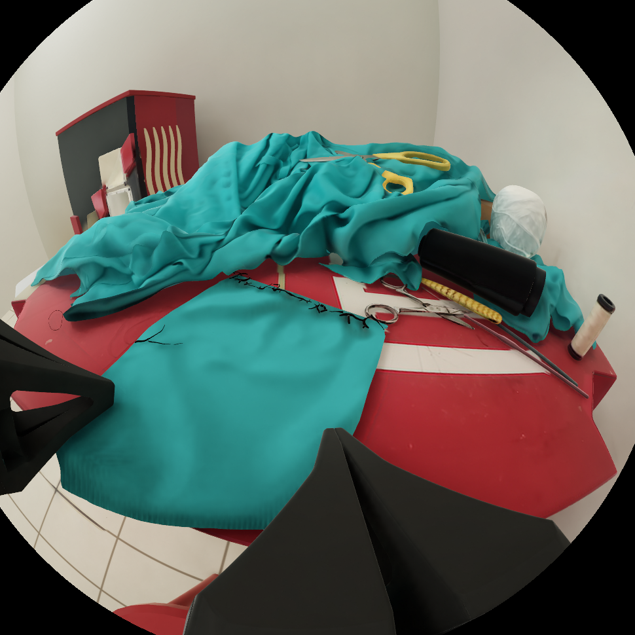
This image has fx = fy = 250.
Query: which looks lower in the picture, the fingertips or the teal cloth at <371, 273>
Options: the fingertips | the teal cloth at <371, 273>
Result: the fingertips
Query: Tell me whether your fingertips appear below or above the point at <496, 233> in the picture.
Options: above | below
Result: below
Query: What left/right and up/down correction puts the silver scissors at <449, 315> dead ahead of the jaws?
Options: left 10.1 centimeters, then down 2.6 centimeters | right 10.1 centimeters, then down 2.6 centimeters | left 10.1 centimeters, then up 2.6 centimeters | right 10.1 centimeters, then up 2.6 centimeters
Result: right 10.1 centimeters, then up 2.6 centimeters
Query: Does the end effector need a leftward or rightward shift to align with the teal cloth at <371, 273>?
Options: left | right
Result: right
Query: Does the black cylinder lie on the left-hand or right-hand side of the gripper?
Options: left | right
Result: right
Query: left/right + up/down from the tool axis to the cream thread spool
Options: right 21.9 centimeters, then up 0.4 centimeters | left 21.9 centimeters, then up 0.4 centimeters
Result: right 21.9 centimeters, then up 0.4 centimeters
